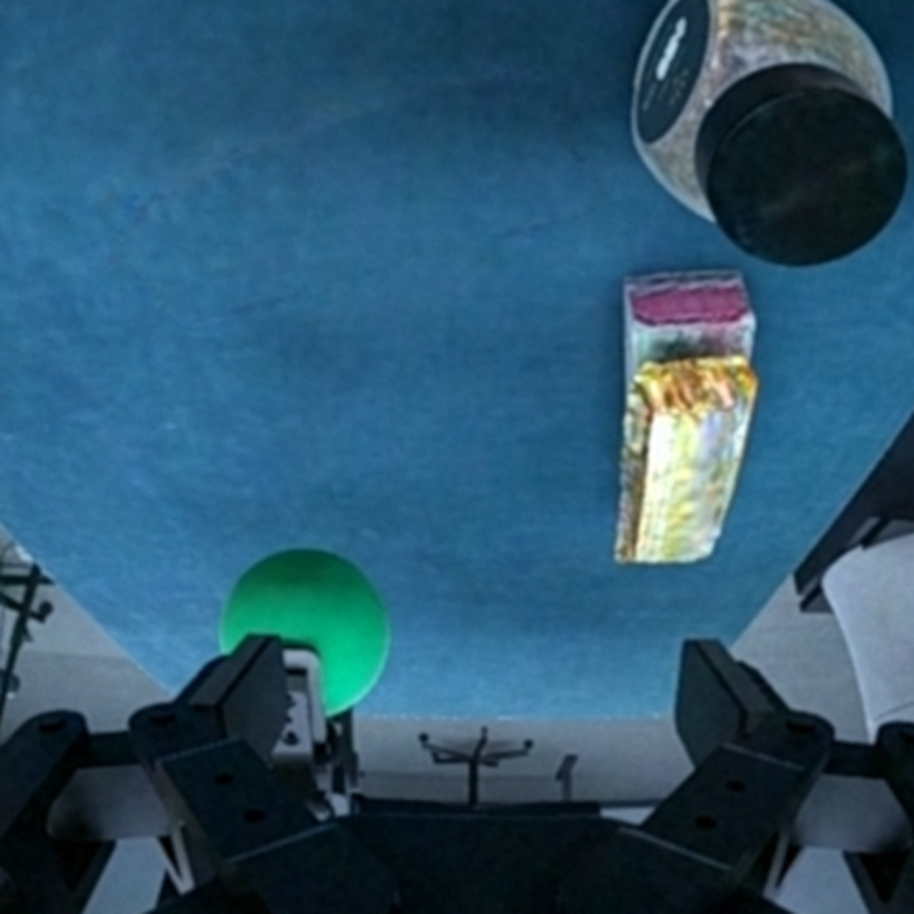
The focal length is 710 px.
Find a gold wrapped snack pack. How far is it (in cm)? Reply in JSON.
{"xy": [691, 442], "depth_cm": 33.5}
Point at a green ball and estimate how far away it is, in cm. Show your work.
Location: (284, 591)
Endpoints: (238, 580), (383, 664)
Apparent size = √((383 - 238)² + (664 - 580)²) = 168 px
Physical size ≈ 6.0 cm
Depth = focal length · physical size / apparent size = 710 · 6.0 / 168 = 25.4 cm
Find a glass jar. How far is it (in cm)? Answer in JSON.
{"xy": [786, 25], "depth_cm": 15.2}
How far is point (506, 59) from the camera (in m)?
0.230
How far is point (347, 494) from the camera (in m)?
0.496
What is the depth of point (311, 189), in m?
0.284
